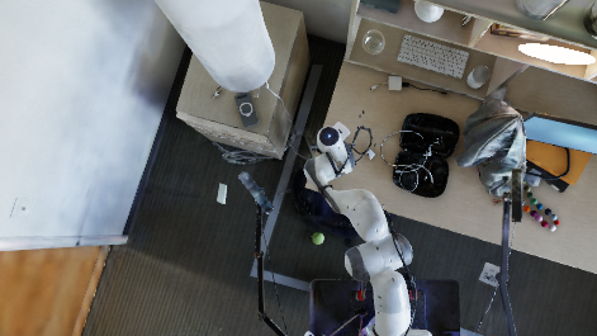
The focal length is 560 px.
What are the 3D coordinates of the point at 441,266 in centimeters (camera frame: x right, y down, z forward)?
(76.1, 52.5, 295.2)

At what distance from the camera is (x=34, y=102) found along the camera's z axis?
1.828 m

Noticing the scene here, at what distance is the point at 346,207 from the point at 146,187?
159.8 cm

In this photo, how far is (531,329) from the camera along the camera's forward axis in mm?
2894

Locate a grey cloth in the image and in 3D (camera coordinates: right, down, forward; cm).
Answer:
[483,147], at (65.0, -7.1, 195.3)

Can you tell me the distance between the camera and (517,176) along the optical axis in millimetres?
1796

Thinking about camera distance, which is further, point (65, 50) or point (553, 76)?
point (553, 76)

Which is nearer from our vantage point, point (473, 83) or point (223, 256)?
point (473, 83)

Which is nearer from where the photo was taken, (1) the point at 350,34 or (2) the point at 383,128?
(1) the point at 350,34

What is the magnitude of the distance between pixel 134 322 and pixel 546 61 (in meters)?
2.362

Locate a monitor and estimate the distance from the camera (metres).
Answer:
(538, 126), 1.887 metres

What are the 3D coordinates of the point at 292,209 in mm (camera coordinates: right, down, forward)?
(-33, 225, 3023)

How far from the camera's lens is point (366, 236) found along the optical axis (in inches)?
68.23

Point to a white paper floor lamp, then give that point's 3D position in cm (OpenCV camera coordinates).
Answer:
[194,4], at (-26.3, -41.4, 144.1)

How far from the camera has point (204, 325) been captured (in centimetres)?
297.7

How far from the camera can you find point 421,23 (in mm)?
1838

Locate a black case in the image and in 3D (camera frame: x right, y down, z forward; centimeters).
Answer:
(439, 126), at (57.3, -17.0, 227.3)

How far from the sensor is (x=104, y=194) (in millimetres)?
2585

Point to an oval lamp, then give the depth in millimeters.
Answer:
[573,58], 1714 millimeters

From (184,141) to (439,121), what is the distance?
4.755 feet

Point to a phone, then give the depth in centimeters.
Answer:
(242, 99), 236.4 centimeters

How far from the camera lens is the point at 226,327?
2970 millimetres

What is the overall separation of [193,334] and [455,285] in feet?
4.806
